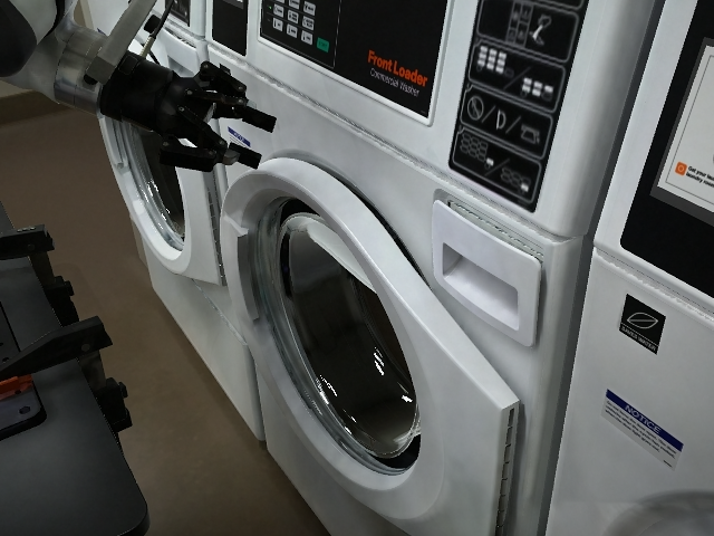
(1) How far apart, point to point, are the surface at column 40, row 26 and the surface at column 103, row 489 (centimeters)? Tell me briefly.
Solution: Around 42.7 centimetres, point to point.
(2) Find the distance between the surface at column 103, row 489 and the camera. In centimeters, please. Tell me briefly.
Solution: It's 54.7 centimetres away.
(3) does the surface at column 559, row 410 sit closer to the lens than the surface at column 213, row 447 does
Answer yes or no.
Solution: Yes
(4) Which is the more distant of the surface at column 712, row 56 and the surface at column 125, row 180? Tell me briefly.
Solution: The farther one is the surface at column 125, row 180.
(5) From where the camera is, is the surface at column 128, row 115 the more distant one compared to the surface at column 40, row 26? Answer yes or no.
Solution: Yes
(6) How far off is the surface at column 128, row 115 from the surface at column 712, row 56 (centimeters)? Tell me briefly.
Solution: roughly 57.2 centimetres
